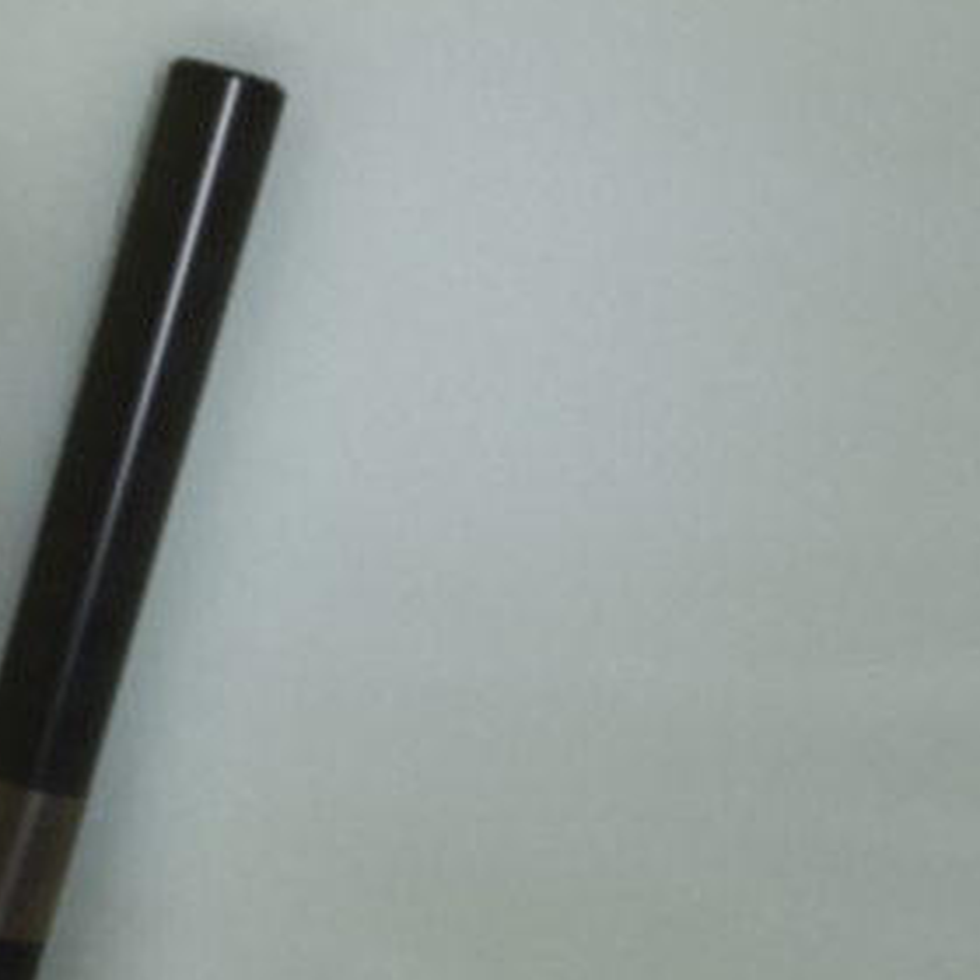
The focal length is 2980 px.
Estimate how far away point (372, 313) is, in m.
0.37
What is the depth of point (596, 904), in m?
0.37
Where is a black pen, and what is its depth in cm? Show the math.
Location: (106, 579)
Edges: (45, 725), (230, 70)
Size in pixels = sqrt((230 - 45)^2 + (725 - 70)^2) = 681 px
True size: about 8.1 cm
Depth = focal length * true size / size in pixels = 2980 * 8.1 / 681 = 35.4 cm
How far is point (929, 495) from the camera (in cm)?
37.5
